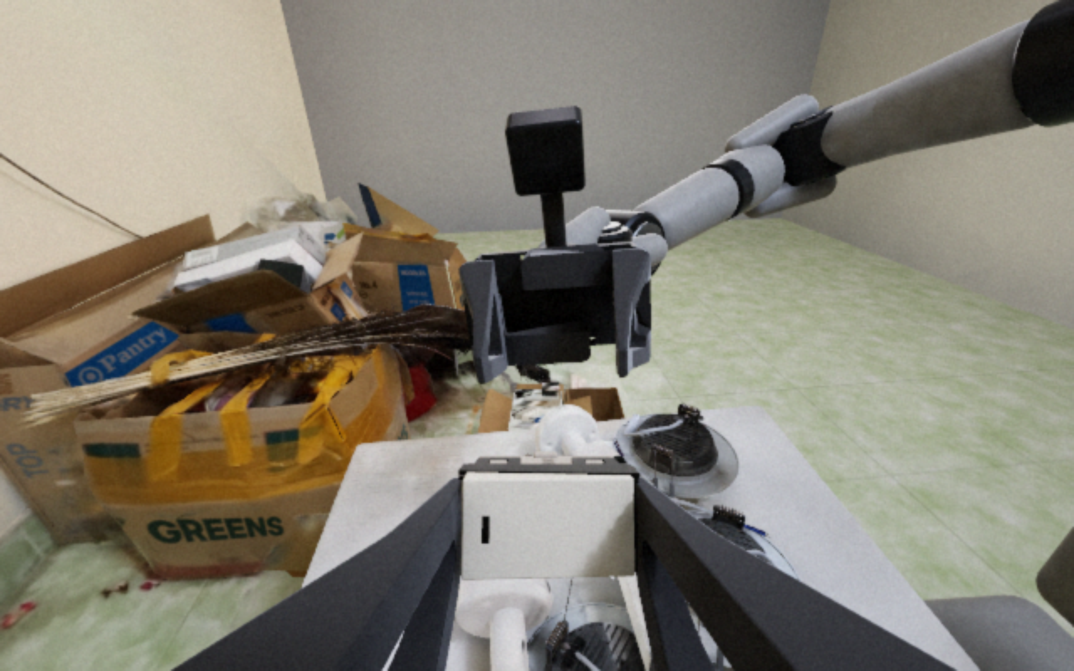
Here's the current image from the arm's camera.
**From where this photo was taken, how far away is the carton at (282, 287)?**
~99.9 centimeters

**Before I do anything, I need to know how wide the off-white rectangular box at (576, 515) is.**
~4.0 centimeters

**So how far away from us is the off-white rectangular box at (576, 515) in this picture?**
~10.1 centimeters

